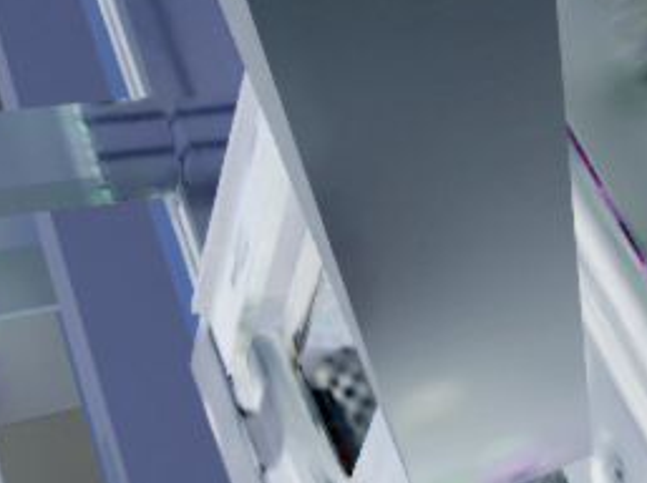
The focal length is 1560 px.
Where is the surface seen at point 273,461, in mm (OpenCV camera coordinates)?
(-11, 49, 343)

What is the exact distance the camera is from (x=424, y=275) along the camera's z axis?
154 mm

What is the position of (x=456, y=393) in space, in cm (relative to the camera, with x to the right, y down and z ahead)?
(1.5, 1.7, 17.7)

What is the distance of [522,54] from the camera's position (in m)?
0.131

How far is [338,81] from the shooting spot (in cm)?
12.7

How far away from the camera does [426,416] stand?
0.179 meters

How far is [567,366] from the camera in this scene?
180 millimetres

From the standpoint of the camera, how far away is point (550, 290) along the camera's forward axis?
0.165m

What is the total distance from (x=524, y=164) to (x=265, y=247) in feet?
0.596

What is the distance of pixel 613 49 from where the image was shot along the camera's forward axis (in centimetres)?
34.1

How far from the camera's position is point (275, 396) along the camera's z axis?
13.29 inches

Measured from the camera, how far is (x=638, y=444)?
216 millimetres

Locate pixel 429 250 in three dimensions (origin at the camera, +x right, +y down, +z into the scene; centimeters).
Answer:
(1.0, 0.1, 15.1)
